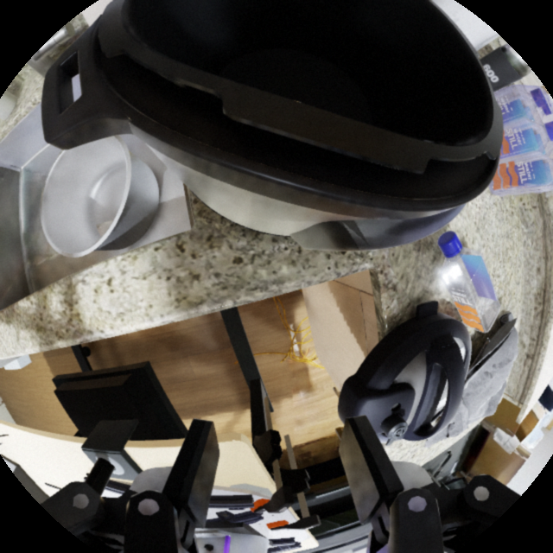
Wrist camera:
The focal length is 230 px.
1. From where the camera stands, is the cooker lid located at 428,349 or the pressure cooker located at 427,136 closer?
pressure cooker
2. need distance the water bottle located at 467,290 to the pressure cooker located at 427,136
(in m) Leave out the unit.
0.228
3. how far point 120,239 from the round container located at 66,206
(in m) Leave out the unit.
0.154
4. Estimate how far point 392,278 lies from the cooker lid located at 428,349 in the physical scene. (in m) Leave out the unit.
0.105
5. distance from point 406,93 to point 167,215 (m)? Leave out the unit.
0.394
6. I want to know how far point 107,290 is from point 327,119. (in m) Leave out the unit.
0.291
